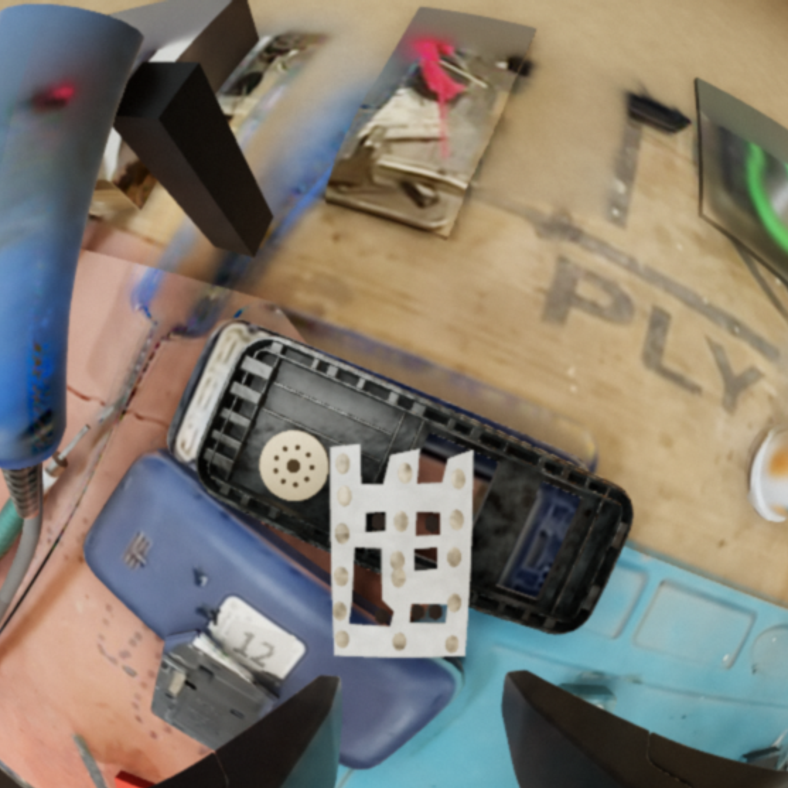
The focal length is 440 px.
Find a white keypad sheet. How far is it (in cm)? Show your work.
Pixel: (369, 641)
Endpoints: (331, 551), (471, 551)
Size in pixels = 471 − 331 = 140 px
Physical size ≈ 3.3 cm
Depth = focal length × physical size / size in pixels = 440 × 3.3 / 140 = 10.4 cm
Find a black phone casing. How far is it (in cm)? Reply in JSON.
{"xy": [265, 459], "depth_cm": 10.5}
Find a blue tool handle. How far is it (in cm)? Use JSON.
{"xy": [40, 72], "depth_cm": 3.8}
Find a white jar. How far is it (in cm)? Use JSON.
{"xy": [783, 471], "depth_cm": 10.5}
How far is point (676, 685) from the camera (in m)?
0.114
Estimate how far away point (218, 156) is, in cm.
8.4
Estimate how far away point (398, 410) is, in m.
0.109
